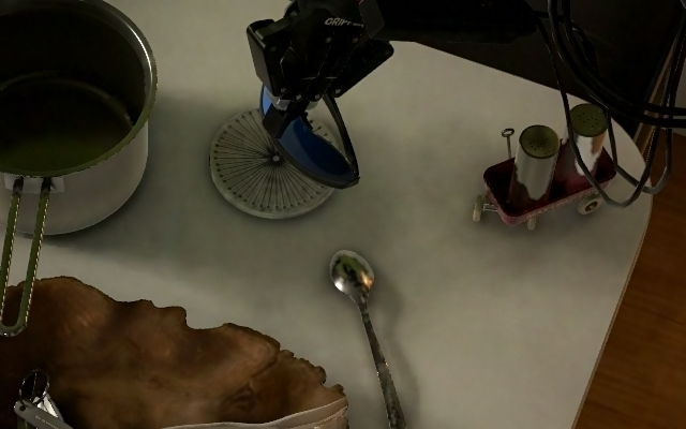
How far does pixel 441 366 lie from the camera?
1.84 metres

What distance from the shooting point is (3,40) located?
1905 mm

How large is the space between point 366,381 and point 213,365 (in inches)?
4.73

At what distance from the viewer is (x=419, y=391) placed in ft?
6.00

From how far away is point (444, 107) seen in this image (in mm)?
1967

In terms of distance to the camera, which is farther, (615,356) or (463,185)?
(615,356)

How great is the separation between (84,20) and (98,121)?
9.0 cm

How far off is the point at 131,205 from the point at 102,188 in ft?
0.20

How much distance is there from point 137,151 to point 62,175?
0.290ft

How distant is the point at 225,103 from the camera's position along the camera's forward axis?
195.9cm

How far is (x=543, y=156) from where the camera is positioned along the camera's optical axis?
1.82 meters

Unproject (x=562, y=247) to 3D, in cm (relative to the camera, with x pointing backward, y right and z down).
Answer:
(-190.2, 17.2, 2.6)

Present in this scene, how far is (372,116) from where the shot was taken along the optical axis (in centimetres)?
195.9

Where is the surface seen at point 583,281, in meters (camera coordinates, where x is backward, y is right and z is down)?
(-1.887, 0.187, 0.052)

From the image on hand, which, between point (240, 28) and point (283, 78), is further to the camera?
point (240, 28)

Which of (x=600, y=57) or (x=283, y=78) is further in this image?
(x=600, y=57)

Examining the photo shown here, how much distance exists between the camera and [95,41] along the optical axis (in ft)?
6.26
